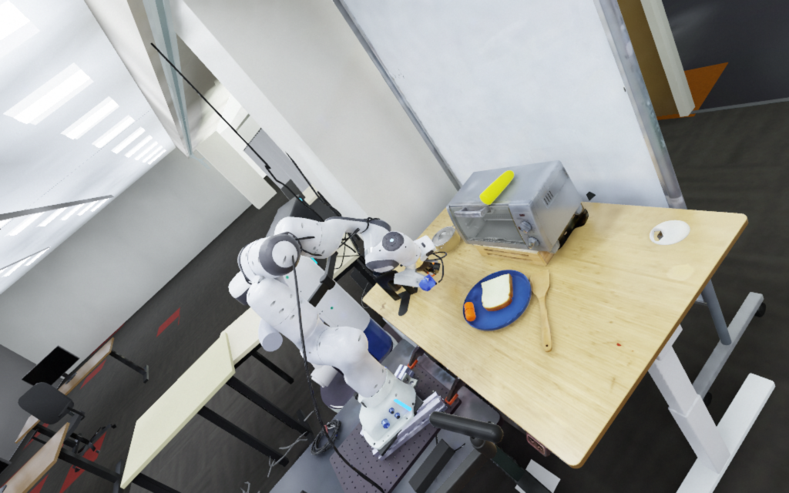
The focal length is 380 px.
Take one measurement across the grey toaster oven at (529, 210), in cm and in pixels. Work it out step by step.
Physical span ≈ 43.5 cm
Edge pixels: (452, 221), (580, 203)
Span in pixels = √((580 - 452)² + (221 - 203)²) = 129 px
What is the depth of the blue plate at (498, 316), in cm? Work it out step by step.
Physical span ≈ 24.3 cm
Edge pixels: (472, 326), (523, 274)
Span in pixels = √((523 - 472)² + (326 - 274)²) = 73 px
Distance = focal length × physical span / span in pixels = 380 × 24.3 / 73 = 126.5 cm
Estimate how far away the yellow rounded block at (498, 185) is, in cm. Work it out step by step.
Physical span ≈ 14.4 cm
Edge pixels: (482, 201), (513, 171)
Span in pixels = √((513 - 482)² + (201 - 171)²) = 43 px
Distance = focal length × physical span / span in pixels = 380 × 14.4 / 43 = 127.3 cm
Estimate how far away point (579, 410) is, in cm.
87.6
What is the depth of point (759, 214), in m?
1.82
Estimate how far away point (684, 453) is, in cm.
137.2
